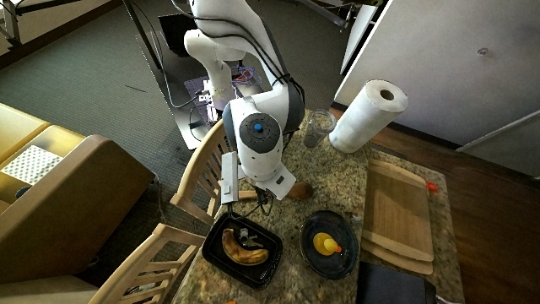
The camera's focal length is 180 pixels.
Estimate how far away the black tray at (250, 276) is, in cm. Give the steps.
True size ~ 22.6 cm
Edges: (210, 230), (276, 269)
Size in pixels = sqrt((276 - 210)**2 + (269 - 230)**2) = 77 px
Distance from the camera = focal length * true size / size in pixels = 180 * 22.6 / 77 = 52.8 cm
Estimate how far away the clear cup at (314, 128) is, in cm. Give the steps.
True size ~ 16.0 cm
Edges: (302, 140), (331, 113)
Size in pixels = sqrt((331 - 302)**2 + (140 - 113)**2) = 40 px
Distance from the camera = focal length * true size / size in pixels = 180 * 16.0 / 40 = 72.0 cm
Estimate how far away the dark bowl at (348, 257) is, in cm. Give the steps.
True size ~ 18.1 cm
Edges: (299, 244), (358, 244)
Size in pixels = 358 - 299 = 59 px
Distance from the camera = focal length * true size / size in pixels = 180 * 18.1 / 59 = 55.2 cm
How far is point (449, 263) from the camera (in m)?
0.715
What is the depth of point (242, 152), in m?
0.299
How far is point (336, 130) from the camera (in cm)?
74.4
